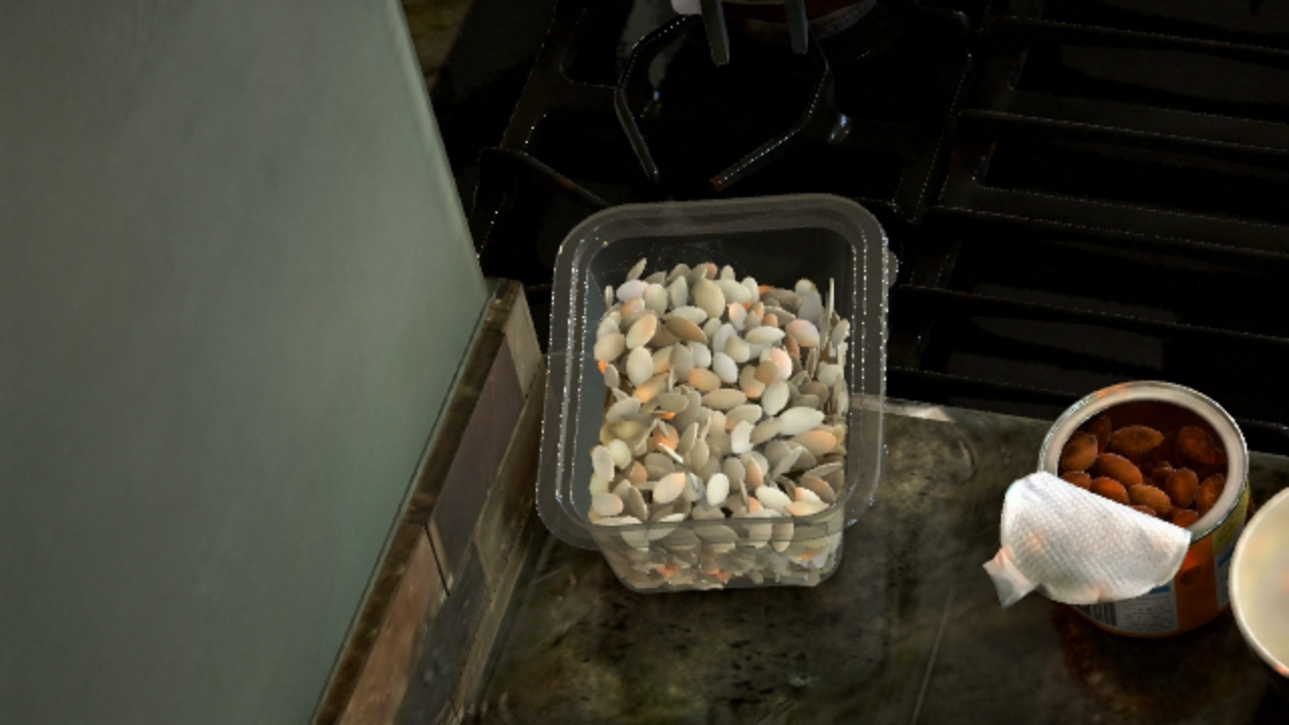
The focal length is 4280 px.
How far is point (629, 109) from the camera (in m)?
2.167
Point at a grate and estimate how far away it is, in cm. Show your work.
Pixel: (637, 109)
Edge pixels: (515, 108), (944, 164)
Apparent size = sqrt((944 - 515)**2 + (164 - 108)**2) = 433 px
Real size ~ 22.7 cm
Distance from the camera = focal length * real size / apparent size = 4280 * 22.7 / 433 = 224.4 cm
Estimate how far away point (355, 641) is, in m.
1.683
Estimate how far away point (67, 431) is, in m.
1.419
